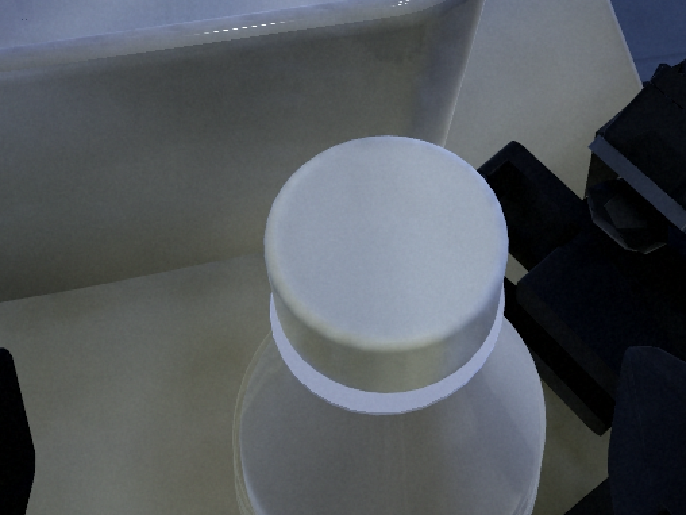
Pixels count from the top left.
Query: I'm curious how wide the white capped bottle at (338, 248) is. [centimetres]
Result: 2.9 centimeters
